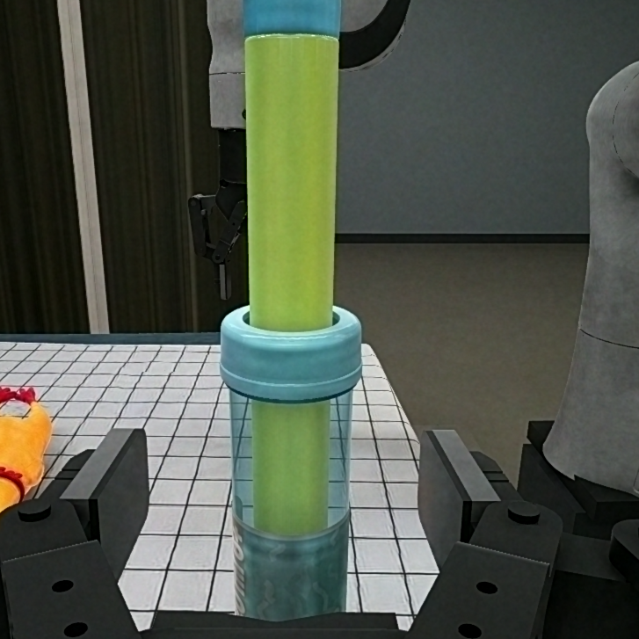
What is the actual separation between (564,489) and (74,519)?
0.65 meters

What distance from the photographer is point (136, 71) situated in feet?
4.31

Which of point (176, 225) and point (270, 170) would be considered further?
point (176, 225)

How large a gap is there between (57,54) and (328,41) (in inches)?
51.00

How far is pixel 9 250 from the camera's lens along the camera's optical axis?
1.20 metres

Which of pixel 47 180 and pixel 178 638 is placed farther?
pixel 47 180

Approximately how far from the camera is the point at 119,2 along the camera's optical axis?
50.05 inches

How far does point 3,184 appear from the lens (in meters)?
1.18

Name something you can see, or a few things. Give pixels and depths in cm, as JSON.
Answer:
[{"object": "blue tube toy", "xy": [305, 541], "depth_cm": 14.4}]

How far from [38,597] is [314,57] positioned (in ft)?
0.32

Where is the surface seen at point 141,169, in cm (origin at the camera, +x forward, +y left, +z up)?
(136.5, 36.3, 30.4)

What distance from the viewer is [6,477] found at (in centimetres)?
57.6

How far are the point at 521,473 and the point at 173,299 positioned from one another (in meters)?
0.91

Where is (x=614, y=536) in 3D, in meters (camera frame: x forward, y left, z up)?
(0.103, -0.045, -0.033)

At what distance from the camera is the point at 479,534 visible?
0.10 metres

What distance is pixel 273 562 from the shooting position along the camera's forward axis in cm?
14.5

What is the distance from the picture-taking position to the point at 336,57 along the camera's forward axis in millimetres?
126
